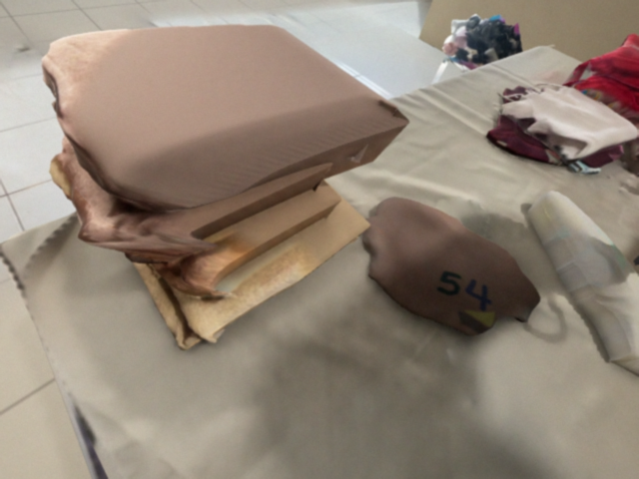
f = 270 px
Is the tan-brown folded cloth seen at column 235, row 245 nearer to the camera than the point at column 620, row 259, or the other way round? tan-brown folded cloth seen at column 235, row 245
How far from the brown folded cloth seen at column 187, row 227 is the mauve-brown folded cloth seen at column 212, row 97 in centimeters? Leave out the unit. 9.3
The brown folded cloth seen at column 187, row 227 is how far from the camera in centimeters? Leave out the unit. 20.1
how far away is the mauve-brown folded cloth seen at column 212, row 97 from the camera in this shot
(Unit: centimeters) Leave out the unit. 18.9
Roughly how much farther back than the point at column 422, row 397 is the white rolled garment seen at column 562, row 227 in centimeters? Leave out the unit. 11.9
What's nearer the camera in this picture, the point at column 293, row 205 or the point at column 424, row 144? point at column 293, row 205
